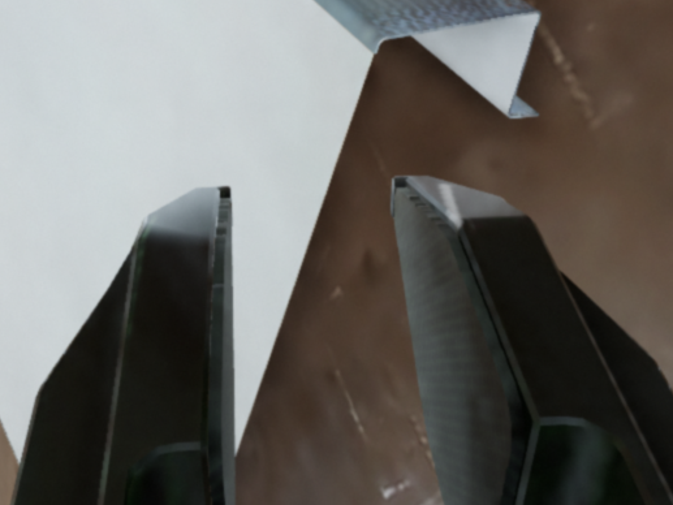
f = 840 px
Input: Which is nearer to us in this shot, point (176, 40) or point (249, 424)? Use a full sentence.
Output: Between point (176, 40) and point (249, 424), the one closer to the camera is point (176, 40).
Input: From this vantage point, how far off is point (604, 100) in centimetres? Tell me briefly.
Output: The camera depth at point (604, 100) is 17.6 centimetres.
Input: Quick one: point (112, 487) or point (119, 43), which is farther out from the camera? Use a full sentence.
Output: Between point (119, 43) and point (112, 487), the greater distance from the camera belongs to point (119, 43).
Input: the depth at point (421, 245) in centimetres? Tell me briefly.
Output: Point (421, 245) sits 9.2 centimetres from the camera.
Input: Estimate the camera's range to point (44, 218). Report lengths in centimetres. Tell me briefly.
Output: Point (44, 218) has a depth from the camera of 30.3 centimetres.
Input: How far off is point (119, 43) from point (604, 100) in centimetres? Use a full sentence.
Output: In the real scene, point (604, 100) and point (119, 43) are separated by 12.3 centimetres, point to point.
